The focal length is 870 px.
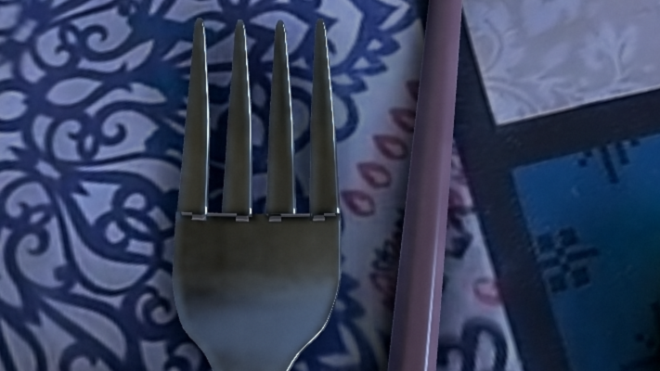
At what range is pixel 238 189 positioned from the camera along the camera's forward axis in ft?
0.444

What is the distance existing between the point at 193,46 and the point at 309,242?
0.116 feet

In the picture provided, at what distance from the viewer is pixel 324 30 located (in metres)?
0.134

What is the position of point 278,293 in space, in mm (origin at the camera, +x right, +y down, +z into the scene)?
(-8, 16, 131)

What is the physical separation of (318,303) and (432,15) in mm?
50

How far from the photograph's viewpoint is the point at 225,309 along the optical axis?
0.130m

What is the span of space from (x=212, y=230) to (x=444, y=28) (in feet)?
0.159

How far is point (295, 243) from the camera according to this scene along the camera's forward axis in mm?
133

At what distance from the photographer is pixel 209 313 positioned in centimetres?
12.9

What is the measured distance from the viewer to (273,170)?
136mm

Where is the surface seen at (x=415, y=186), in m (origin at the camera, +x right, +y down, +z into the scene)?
(0.013, 0.000, 0.132)

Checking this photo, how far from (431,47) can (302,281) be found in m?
0.042

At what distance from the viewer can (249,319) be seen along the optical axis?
0.424 feet

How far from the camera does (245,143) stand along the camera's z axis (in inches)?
5.36

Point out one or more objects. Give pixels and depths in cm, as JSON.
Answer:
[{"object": "pink chopstick", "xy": [407, 328], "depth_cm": 12.6}, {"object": "metal fork", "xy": [271, 275], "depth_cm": 13.2}]
